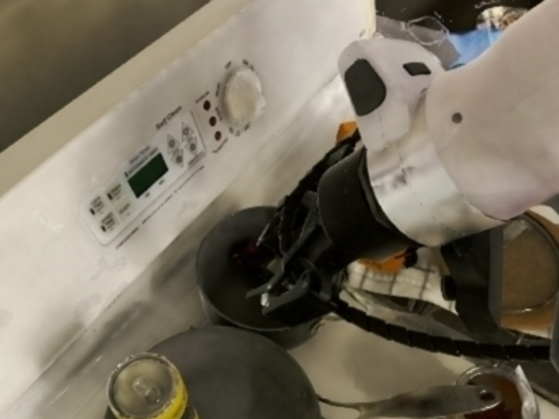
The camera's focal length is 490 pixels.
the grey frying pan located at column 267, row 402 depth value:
48.8 centimetres
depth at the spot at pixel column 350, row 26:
66.6 centimetres
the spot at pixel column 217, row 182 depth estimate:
53.2 centimetres
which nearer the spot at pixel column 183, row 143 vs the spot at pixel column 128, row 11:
the spot at pixel column 183, row 143
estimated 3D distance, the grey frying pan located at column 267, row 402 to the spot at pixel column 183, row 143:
27.7 centimetres
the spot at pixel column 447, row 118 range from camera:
24.6 centimetres
